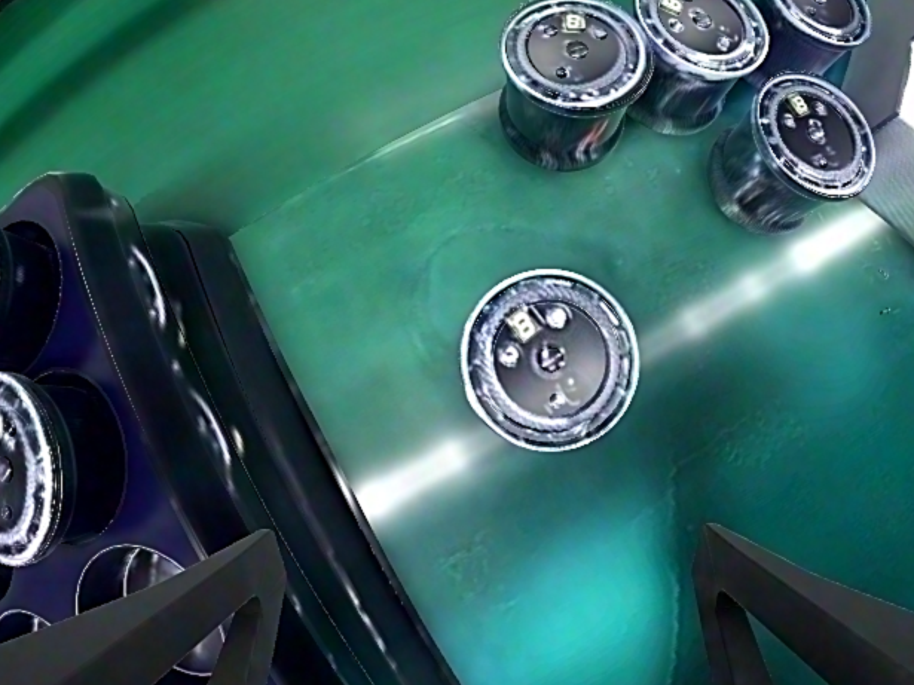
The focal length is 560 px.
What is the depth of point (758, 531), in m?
0.285
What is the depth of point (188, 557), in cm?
18.5
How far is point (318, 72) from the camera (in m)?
0.300
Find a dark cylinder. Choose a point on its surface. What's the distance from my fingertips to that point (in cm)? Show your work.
Where the fingertips would meet: pixel (487, 556), depth ≈ 11.2 cm
Dark cylinder: pixel (583, 379), depth ≈ 22.0 cm
Ahead = object depth - fingertip depth = 22.0 - 11.2 = 10.8 cm
Right of the fingertips ≈ 4.0 cm
Down from the fingertips ≈ -3.9 cm
Total distance = √(ahead² + right² + down²) = √(10.8² + 4.0² + (-3.9)²) = 12.2 cm
